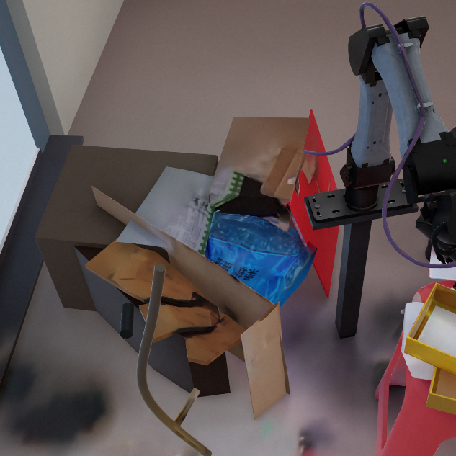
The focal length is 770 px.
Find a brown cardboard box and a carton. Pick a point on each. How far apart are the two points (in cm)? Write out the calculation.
Brown cardboard box: pixel (260, 371), depth ≈ 167.1 cm
Carton: pixel (267, 155), depth ≈ 181.9 cm
Offset across the image ≈ 49.2 cm
Depth offset = 181.9 - 167.1 = 14.8 cm
Total distance = √(offset across the image² + depth offset²) = √(49.2² + 14.8²) = 51.4 cm
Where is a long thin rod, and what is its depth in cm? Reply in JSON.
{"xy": [140, 372], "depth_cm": 150.3}
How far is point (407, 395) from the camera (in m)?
1.408
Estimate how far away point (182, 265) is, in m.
1.749
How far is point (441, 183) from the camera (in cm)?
107.6
